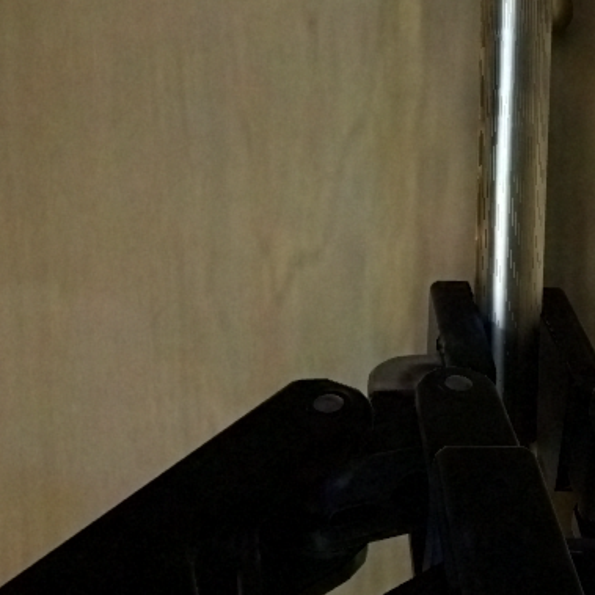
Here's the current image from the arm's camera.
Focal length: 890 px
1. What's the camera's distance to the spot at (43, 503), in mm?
About 248 millimetres
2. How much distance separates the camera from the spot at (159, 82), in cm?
About 21.8 centimetres
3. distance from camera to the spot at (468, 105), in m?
About 0.184 metres
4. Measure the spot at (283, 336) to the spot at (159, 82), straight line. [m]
About 0.068 metres
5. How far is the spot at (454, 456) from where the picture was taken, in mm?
About 100 millimetres
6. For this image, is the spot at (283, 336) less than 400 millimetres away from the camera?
Yes
